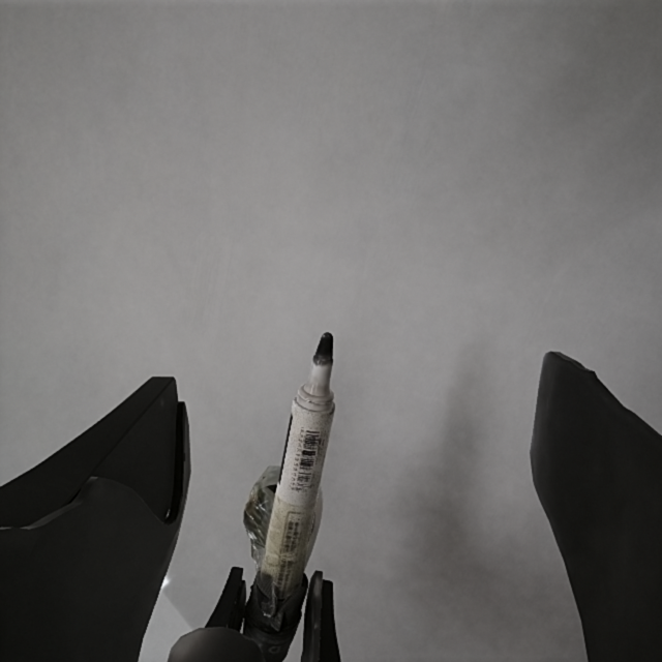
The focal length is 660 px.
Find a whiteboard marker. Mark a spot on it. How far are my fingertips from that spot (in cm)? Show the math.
Where the fingertips would meet: pixel (359, 414), depth ≈ 12.9 cm
Whiteboard marker: pixel (278, 534), depth ≈ 23.6 cm
Forward = object depth - fingertip depth = 23.6 - 12.9 = 10.7 cm
Right of the fingertips ≈ -2.4 cm
Down from the fingertips ≈ 5.6 cm
Straight-line distance = sqrt(forward^2 + right^2 + down^2) = sqrt(10.7^2 + (-2.4)^2 + 5.6^2) = 12.3 cm
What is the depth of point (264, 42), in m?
0.236
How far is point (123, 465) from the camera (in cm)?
10.0
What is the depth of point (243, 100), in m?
0.248
